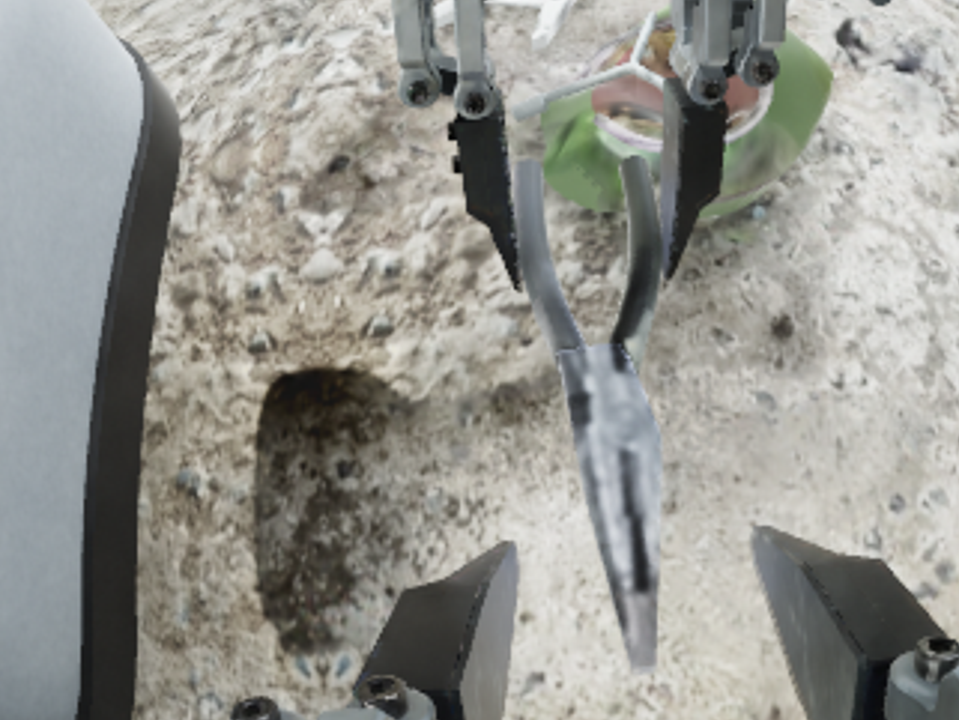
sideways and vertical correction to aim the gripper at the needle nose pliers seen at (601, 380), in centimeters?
left: 0.5 cm / up: 2.2 cm
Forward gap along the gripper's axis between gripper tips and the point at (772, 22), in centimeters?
roughly 3.5 cm
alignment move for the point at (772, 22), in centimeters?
right: 3.2 cm / up: 10.7 cm
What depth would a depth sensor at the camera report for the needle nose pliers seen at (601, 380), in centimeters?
roughly 18.0 cm
